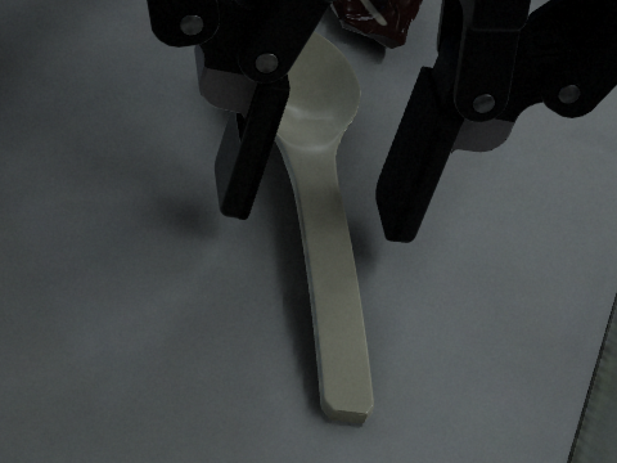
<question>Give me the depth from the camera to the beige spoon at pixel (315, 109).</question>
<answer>44.3 cm</answer>
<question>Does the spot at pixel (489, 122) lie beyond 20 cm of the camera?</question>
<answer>yep</answer>
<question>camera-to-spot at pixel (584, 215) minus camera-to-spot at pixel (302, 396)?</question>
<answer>9.3 cm</answer>
